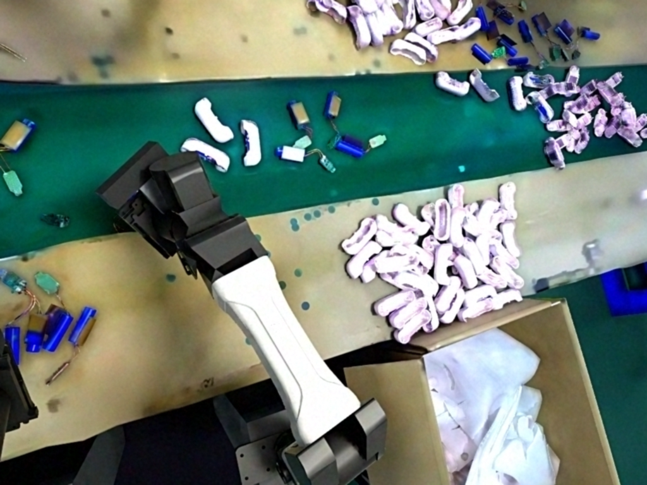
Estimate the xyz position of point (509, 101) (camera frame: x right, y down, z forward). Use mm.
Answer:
(498, -378, 1144)

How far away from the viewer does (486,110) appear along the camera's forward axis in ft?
3.638

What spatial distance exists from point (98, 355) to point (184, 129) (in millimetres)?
436

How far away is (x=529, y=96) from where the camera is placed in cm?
115.1

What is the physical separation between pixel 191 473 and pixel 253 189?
1.059 meters

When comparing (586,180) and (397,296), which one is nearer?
(397,296)

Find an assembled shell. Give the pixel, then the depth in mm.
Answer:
[193,144], 800 mm

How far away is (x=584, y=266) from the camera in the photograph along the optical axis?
1.132m

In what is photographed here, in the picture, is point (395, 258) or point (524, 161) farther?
point (524, 161)

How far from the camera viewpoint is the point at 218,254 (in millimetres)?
443

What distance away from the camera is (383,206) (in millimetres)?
943

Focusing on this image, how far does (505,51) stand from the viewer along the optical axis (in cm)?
112.8

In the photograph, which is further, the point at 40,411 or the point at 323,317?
the point at 323,317

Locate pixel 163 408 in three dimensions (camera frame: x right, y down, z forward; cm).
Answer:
(-27.3, 28.4, 72.9)

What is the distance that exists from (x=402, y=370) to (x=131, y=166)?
605mm

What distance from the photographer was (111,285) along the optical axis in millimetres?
730

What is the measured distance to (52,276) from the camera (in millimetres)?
702

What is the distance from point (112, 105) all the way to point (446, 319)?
31.08 inches
